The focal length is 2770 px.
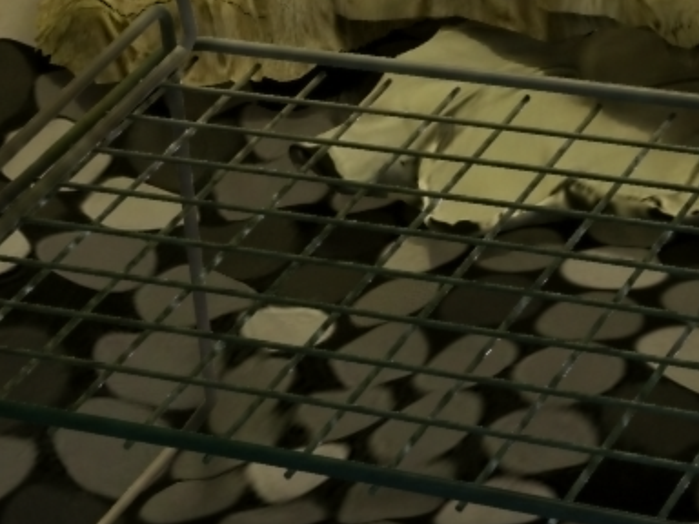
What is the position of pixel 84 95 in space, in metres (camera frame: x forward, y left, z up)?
(1.365, 0.130, 0.082)

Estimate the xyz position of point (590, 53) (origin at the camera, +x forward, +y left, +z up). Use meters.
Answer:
(1.248, -0.107, 0.093)

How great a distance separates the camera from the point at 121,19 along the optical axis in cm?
136.0

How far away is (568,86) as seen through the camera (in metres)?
0.983

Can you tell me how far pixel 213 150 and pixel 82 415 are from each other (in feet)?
1.645

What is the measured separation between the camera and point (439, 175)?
1215 millimetres

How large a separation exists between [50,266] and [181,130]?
15.4cm

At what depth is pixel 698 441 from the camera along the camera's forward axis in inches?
40.50

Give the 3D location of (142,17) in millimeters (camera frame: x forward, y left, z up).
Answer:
(1021, 76, 90)

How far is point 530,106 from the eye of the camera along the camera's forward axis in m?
1.222

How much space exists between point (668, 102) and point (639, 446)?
141 mm

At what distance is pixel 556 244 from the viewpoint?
1.185 metres

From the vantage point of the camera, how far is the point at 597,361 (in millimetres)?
1084

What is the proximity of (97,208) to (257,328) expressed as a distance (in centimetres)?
14.2

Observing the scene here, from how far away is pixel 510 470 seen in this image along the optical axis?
1.035 m

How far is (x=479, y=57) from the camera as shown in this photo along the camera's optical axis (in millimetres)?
1264
